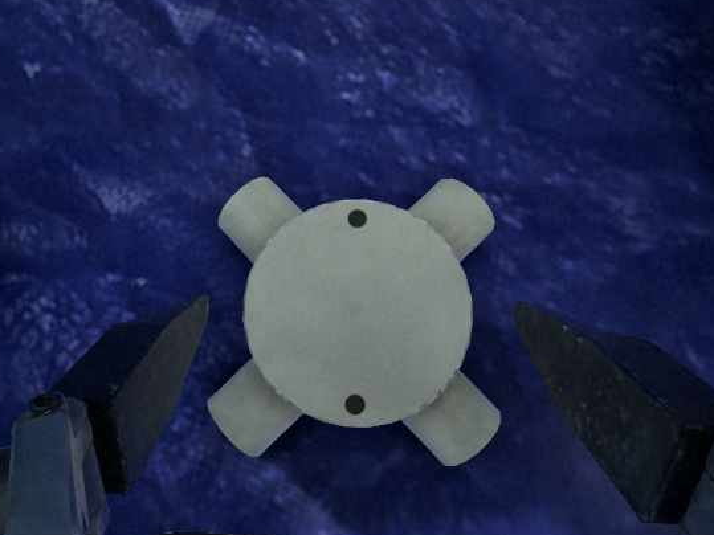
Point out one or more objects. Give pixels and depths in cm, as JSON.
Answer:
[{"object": "white fitting", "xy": [351, 290], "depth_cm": 13.1}]

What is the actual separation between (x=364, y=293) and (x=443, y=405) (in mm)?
41

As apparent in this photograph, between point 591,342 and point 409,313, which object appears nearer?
point 591,342

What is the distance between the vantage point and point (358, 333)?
0.129m

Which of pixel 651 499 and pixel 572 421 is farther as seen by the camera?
pixel 572 421

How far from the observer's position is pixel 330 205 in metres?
0.134

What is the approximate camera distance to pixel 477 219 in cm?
14.9

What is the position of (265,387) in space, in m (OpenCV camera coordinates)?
(-0.028, 0.037, 0.133)

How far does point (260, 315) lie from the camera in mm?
127

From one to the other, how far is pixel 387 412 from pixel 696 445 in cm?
6.8

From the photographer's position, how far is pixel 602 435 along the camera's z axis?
0.301 ft

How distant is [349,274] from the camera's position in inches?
5.17

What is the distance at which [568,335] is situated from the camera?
10.4cm

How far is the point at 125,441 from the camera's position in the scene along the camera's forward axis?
0.235 ft

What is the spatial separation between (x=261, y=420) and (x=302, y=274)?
46 mm

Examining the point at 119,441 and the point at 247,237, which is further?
the point at 247,237

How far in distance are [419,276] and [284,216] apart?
47mm

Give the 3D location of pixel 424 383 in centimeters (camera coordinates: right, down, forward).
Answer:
(1.8, 3.2, 12.8)
